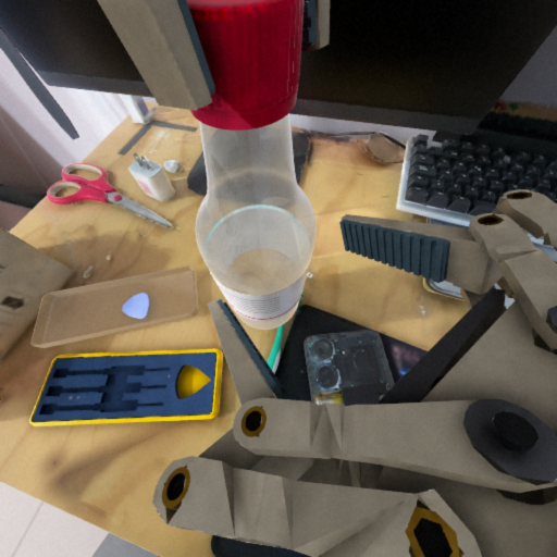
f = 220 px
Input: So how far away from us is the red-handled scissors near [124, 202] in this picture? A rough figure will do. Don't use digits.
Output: thirty-one centimetres
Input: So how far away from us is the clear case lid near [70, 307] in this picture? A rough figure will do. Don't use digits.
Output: twenty-five centimetres
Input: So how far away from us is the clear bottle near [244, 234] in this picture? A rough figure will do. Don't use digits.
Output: nine centimetres
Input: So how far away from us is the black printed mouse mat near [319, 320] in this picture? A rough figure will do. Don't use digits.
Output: twenty-four centimetres
